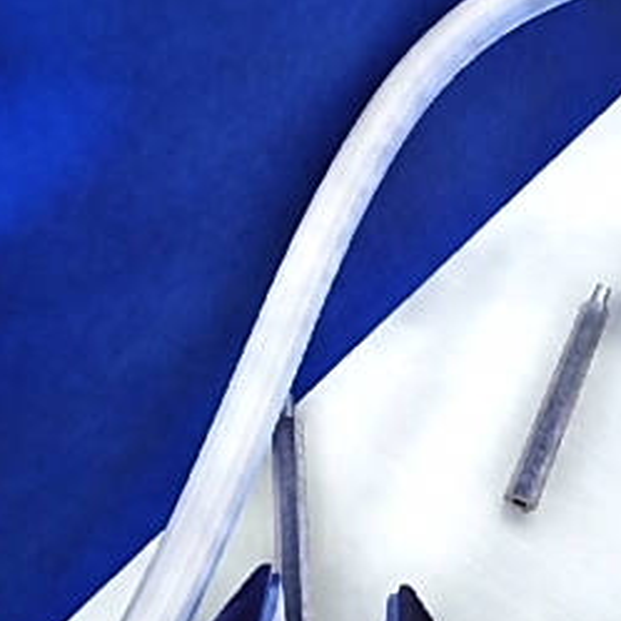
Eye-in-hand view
<question>I need to know which of the surface at (435, 275) and the surface at (370, 440) is farther from the camera.</question>
<answer>The surface at (435, 275)</answer>
<question>I need to know which of the surface at (158, 582) and the surface at (532, 549) is farther from the camera.</question>
<answer>The surface at (532, 549)</answer>
<question>Guess how far the surface at (357, 554) is from the lens. Give it in centimetres.</question>
<answer>13.2 cm</answer>
<question>Judging from the image, how far is the surface at (350, 597) from the metal spacer at (534, 482) (centimetres)?</question>
<answer>3.4 cm</answer>
<question>depth from camera for the metal spacer at (534, 482)
Give it in centimetres.</question>
<answer>13.1 cm</answer>
